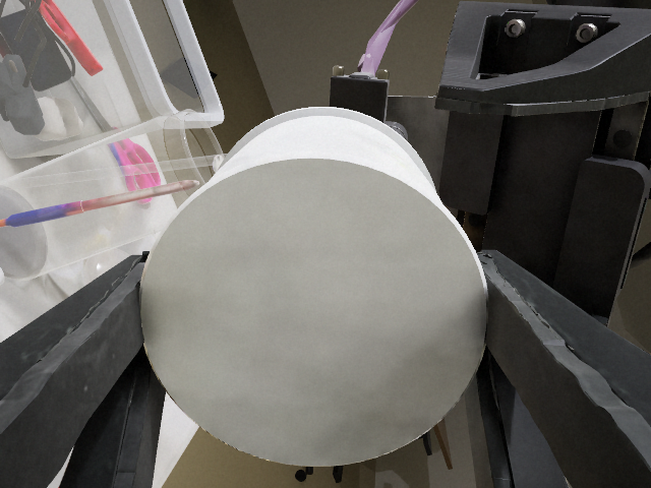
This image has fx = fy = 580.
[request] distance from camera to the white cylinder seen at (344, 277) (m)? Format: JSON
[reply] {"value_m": 0.078}
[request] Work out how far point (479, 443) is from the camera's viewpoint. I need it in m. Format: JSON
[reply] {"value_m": 0.085}
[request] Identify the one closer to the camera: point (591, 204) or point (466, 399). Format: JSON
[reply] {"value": "point (466, 399)"}
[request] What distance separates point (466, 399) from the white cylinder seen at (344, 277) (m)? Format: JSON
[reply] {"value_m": 0.031}
